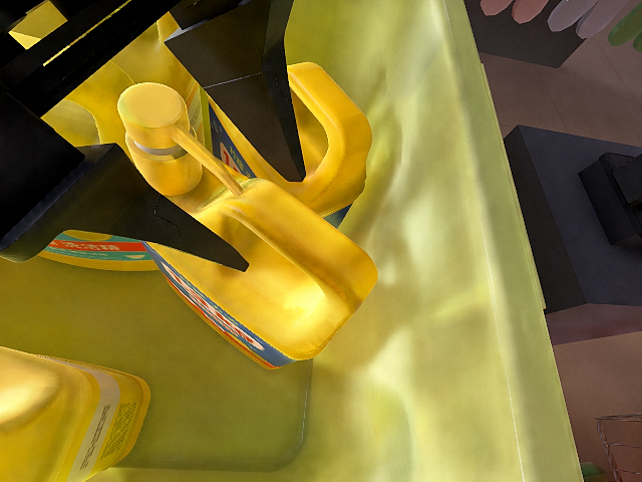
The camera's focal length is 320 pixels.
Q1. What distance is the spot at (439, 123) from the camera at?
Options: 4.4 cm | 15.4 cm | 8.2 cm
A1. 15.4 cm

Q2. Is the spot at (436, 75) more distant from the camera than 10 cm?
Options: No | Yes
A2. Yes

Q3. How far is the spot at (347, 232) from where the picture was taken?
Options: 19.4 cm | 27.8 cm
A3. 27.8 cm

